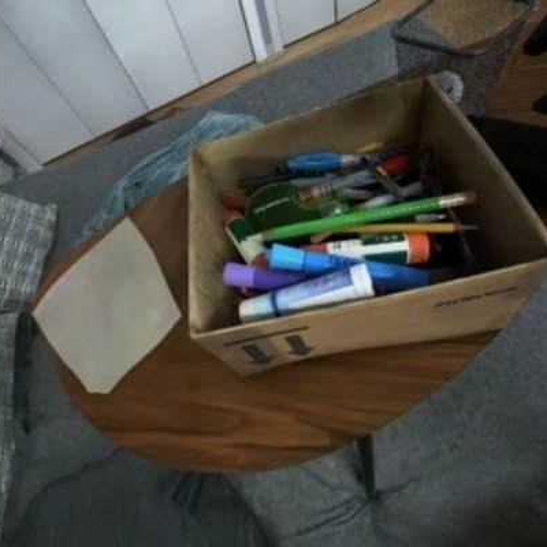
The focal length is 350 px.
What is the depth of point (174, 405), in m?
0.323
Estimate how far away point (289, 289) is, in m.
0.239
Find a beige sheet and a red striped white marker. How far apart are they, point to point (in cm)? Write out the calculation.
Beige sheet: pixel (96, 345), depth ~ 37.8 cm
Red striped white marker: pixel (342, 182), depth ~ 33.3 cm
Gap across the image ~ 30.5 cm
Depth gap = 37.8 - 33.3 = 4.5 cm
Distance = sqrt(gap across the image**2 + depth gap**2) = sqrt(30.5**2 + 4.5**2) = 30.8 cm
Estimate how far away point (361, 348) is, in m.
0.302
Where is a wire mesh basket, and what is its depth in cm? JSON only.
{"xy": [428, 47], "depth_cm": 32.0}
